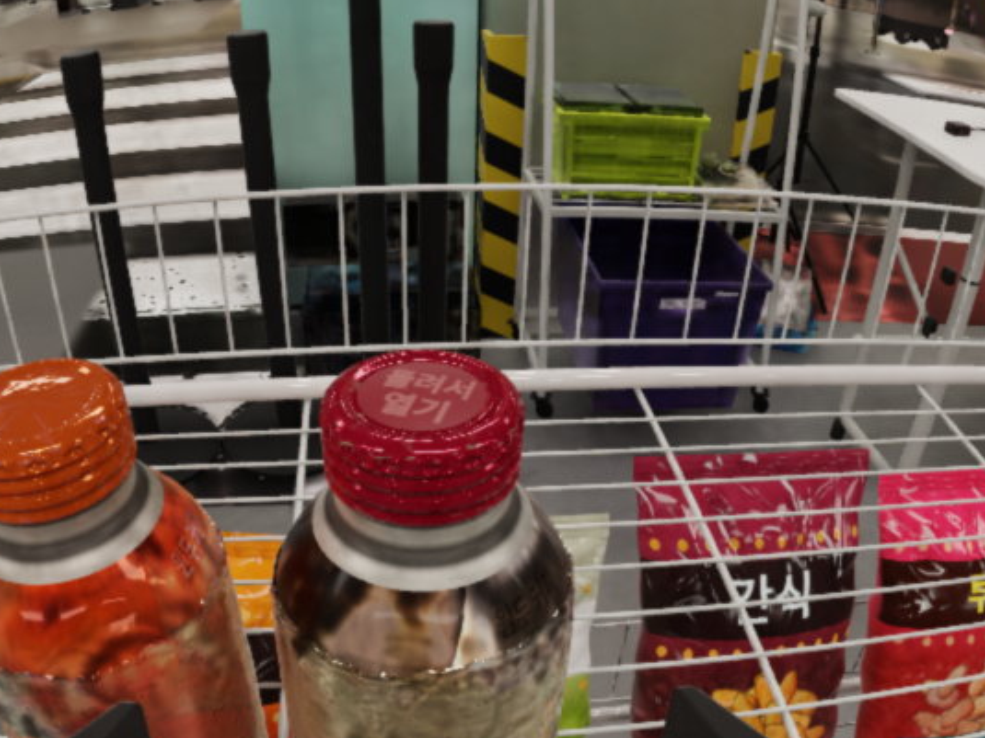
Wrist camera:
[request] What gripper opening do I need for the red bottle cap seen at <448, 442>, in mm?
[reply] 36 millimetres
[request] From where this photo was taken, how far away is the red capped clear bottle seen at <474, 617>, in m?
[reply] 0.158 metres
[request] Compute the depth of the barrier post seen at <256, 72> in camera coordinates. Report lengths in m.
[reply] 1.357 metres
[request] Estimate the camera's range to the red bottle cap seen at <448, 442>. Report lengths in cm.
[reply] 14.5 centimetres
